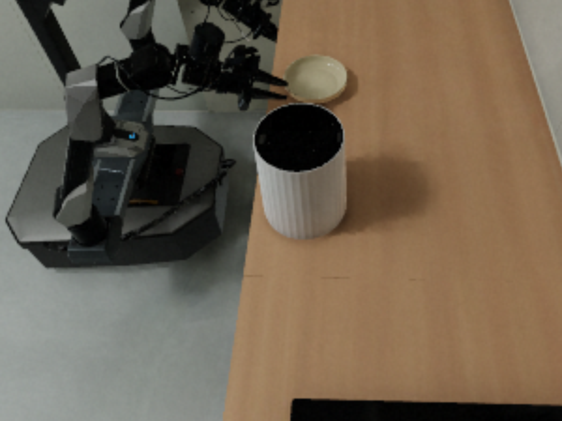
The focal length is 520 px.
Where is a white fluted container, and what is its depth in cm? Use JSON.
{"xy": [283, 165], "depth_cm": 78.6}
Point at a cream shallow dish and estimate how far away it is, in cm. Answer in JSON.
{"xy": [328, 75], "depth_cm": 118.0}
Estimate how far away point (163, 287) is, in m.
1.704
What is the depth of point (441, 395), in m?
0.757
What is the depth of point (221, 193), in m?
1.786
